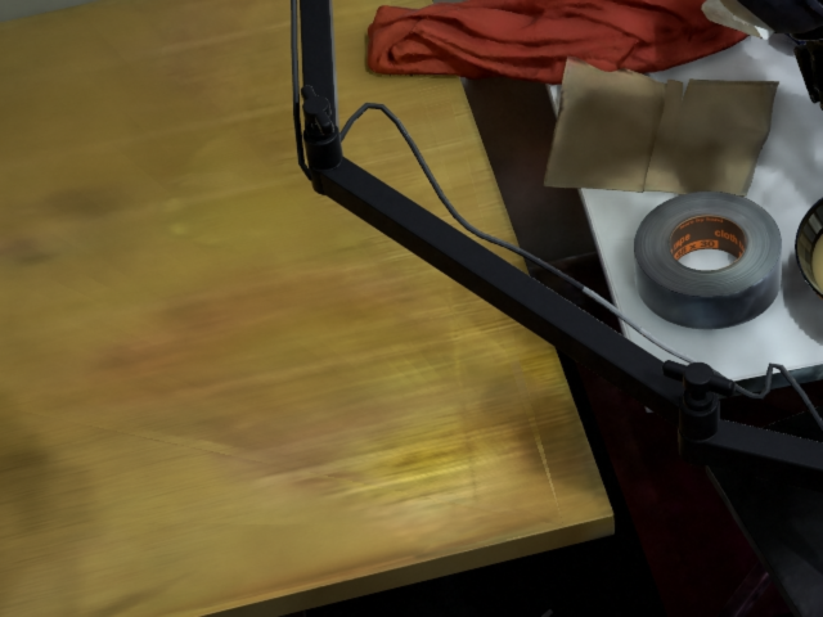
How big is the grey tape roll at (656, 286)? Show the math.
Actual size ≈ 14.4 cm
Edges: (634, 260), (781, 260)
Size in the image = 781 - 634 = 147 px
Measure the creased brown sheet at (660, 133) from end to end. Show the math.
Actual size ≈ 22.3 cm
Edges: (556, 121), (763, 146)
Size in the image = √((763 - 556)² + (146 - 121)²) = 209 px
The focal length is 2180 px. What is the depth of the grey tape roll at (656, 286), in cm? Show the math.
Depth = focal length · actual size / size in the image = 2180 · 14.4 / 147 = 213.6 cm
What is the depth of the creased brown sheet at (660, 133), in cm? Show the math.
Depth = focal length · actual size / size in the image = 2180 · 22.3 / 209 = 232.6 cm
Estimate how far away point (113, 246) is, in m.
2.313
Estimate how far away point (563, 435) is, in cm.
207.7
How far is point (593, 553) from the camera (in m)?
2.866
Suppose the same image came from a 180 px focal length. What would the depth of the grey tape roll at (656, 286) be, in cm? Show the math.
Depth = focal length · actual size / size in the image = 180 · 14.4 / 147 = 17.6 cm
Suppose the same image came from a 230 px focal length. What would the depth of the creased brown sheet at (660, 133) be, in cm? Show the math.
Depth = focal length · actual size / size in the image = 230 · 22.3 / 209 = 24.5 cm
